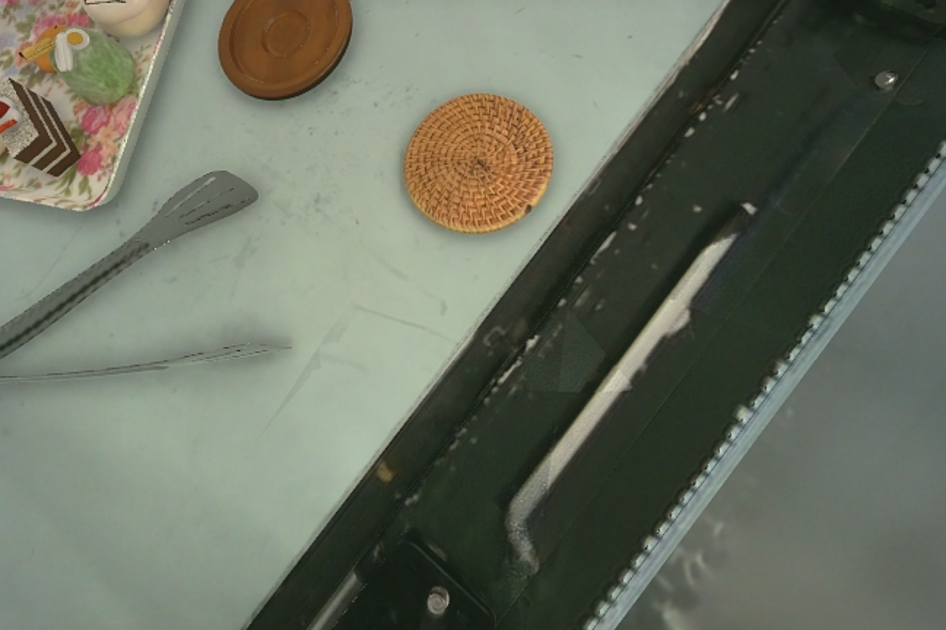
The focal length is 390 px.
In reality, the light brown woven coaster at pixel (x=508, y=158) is 4 in wide.
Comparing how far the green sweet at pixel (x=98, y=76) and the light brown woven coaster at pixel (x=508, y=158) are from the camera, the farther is the green sweet.
